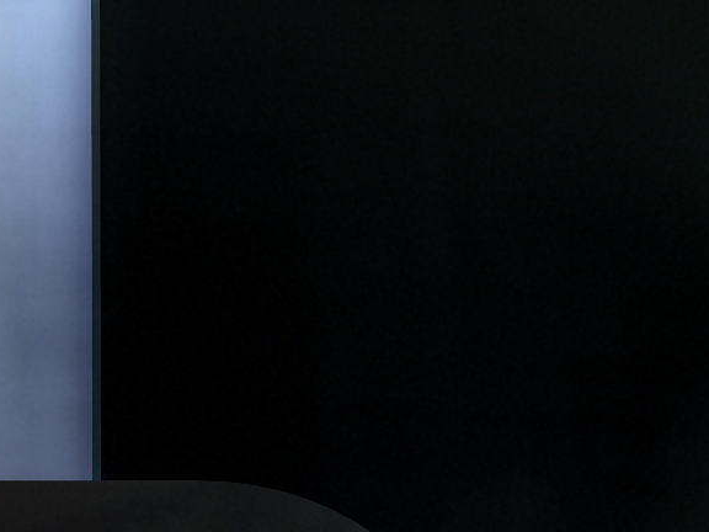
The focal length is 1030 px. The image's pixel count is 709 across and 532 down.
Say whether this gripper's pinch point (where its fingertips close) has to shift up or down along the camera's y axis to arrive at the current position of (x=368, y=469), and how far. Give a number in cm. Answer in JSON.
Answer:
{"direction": "down", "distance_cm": 1.8}

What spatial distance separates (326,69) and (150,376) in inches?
1.72

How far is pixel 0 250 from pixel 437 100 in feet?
0.216

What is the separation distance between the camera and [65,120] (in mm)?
142

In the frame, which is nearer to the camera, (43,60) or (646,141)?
(646,141)

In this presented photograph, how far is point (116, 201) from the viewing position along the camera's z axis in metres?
0.129

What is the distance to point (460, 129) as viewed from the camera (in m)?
0.121

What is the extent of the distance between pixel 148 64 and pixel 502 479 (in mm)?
66

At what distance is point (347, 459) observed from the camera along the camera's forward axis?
125 mm

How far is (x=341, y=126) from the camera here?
0.123m

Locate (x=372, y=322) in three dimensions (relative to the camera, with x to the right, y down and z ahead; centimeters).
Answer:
(0.2, 0.7, 12.4)

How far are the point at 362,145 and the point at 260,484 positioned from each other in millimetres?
43

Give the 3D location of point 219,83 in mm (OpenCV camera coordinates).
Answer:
(-16, -22, 126)

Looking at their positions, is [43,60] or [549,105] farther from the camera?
[43,60]

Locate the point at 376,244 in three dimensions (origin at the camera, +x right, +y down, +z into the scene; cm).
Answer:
(0.3, -0.3, 12.3)

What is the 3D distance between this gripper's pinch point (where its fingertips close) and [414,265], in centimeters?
2.0

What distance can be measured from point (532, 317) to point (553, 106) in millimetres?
25

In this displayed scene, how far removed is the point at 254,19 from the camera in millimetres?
125

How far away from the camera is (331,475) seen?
12.5 centimetres

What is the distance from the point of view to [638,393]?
4.69 inches

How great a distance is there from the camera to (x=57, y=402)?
5.67 inches

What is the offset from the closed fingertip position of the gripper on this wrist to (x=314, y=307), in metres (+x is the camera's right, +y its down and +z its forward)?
(-0.005, -0.002, 0.019)

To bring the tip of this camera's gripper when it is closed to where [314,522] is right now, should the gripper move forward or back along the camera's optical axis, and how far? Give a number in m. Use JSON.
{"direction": "back", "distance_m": 0.082}
